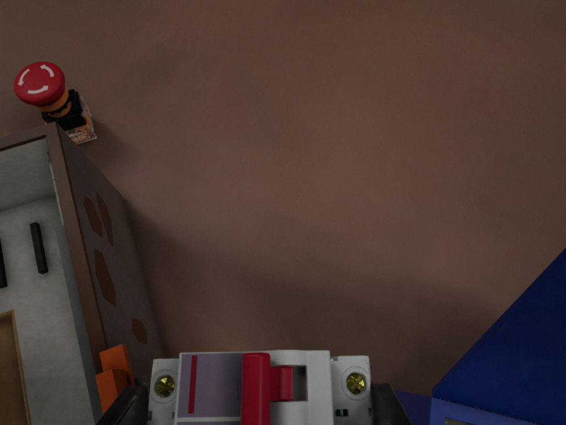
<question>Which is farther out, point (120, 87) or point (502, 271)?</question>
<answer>point (120, 87)</answer>
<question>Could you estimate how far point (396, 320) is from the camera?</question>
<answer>0.344 m</answer>
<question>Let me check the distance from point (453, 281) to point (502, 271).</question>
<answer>0.045 m</answer>
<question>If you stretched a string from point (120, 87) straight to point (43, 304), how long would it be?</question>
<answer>0.230 m</answer>
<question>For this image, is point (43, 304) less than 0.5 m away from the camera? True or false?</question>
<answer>true</answer>
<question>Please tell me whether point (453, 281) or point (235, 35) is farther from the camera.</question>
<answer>point (235, 35)</answer>
